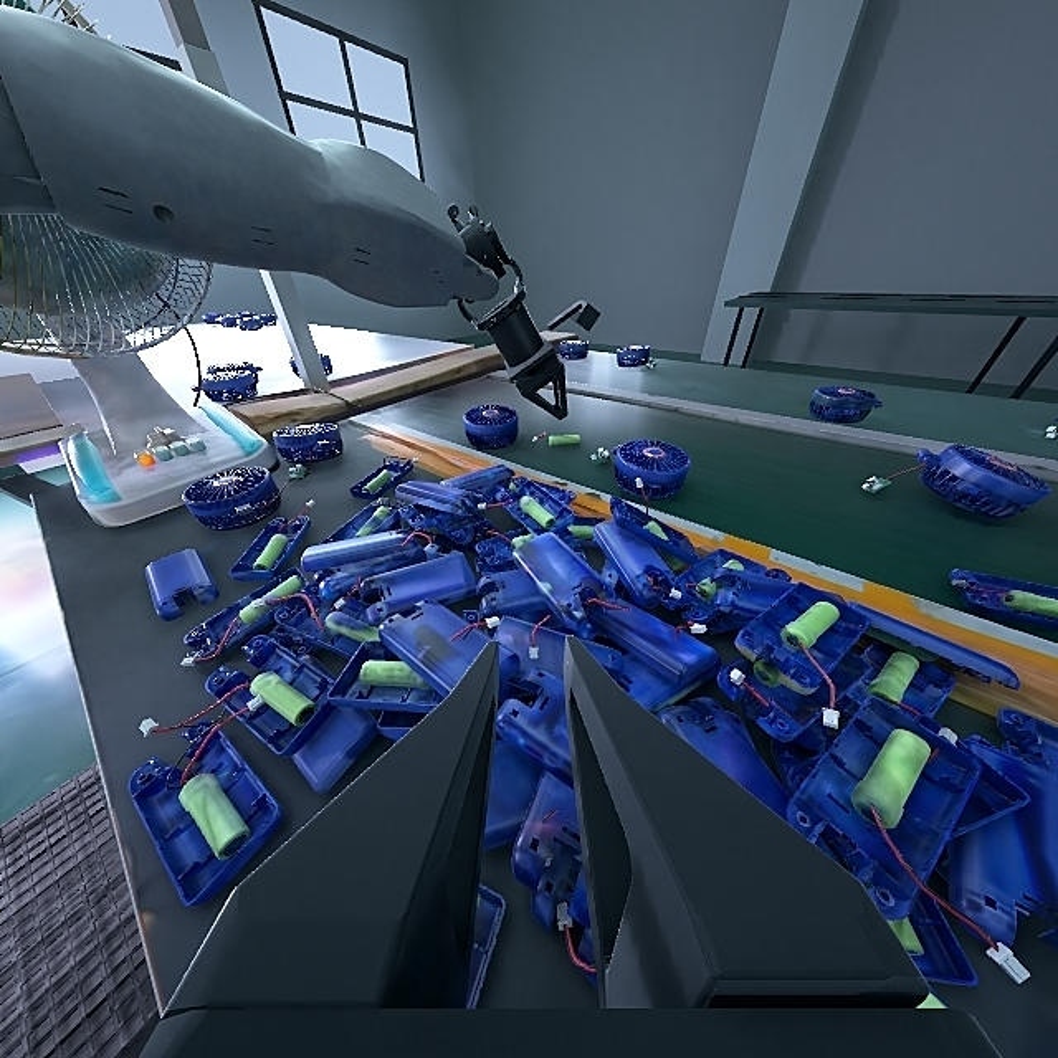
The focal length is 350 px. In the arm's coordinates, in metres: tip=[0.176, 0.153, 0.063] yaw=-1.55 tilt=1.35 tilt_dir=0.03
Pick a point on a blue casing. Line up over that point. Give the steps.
Blue casing: at (361, 544)
Spot straight below the gripper: (534, 782)
Offset right in the picture ≈ -0.145 m
Offset up in the picture ≈ 0.165 m
Picture right, in the arm's axes = (cos(yaw), sin(yaw)) = (cos(-1.55), sin(-1.55)) = (0.021, -1.000)
Picture up, in the arm's axes = (-sin(yaw), cos(yaw)) = (1.000, 0.021)
Move = offset right × picture right + offset up × picture up = -0.145 × (0.021, -1.000) + 0.165 × (1.000, 0.021) = (0.162, 0.148) m
Target = tip + move = (0.176, 0.153) + (0.162, 0.148) = (0.338, 0.301) m
Distance to move = √(0.162² + 0.148²) = 0.219 m
Already lined up (within 0.02 m)? 0.219 ≥ 0.02, so no
